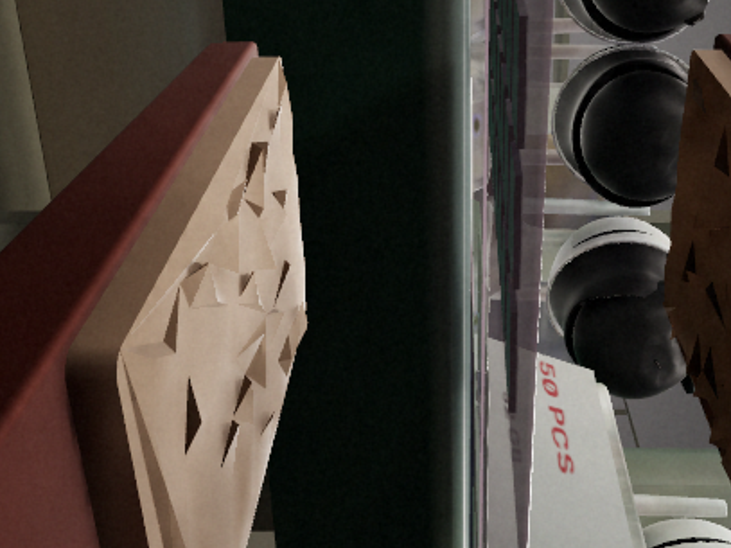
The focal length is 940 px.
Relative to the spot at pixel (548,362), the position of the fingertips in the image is higher.
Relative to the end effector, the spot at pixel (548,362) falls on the right.
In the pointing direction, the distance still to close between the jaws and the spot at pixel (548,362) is 354 millimetres.
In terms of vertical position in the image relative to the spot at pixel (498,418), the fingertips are further up.
